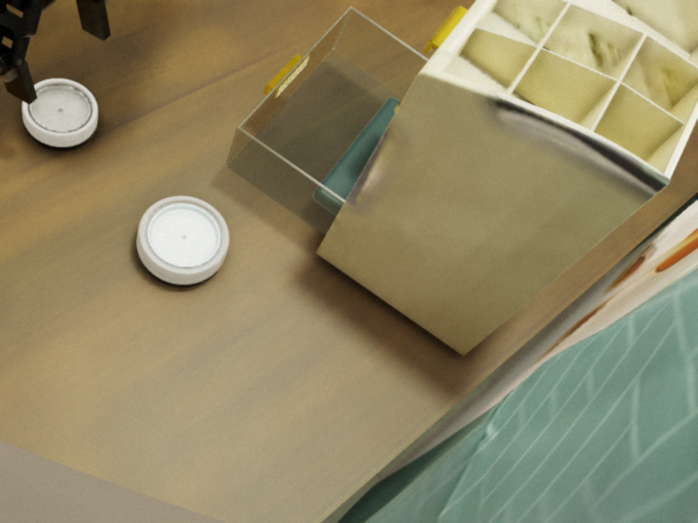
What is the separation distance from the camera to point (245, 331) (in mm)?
656

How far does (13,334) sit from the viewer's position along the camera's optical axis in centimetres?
60.1

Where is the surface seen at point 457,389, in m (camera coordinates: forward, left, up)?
(0.688, -0.091, -0.107)

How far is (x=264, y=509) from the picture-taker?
1.963 feet

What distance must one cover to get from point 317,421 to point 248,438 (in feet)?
0.18

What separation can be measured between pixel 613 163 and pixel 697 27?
0.653 feet

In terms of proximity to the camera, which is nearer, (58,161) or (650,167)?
(650,167)

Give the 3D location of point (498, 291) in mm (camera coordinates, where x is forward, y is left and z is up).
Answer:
(604, -110, -22)

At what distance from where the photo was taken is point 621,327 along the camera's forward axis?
36.1 centimetres

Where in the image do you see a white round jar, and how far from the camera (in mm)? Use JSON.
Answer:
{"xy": [196, 245], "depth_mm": 653}

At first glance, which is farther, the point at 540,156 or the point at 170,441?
the point at 170,441

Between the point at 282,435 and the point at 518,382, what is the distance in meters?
0.21

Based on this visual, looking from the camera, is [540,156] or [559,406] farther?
[540,156]

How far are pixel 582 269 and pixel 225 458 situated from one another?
38.7 cm

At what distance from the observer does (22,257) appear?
62.9 cm

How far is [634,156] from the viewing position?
1.506 feet

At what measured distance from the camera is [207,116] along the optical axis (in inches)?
29.01

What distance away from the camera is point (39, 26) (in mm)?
727

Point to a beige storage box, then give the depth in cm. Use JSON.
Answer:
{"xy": [542, 169], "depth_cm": 49.5}
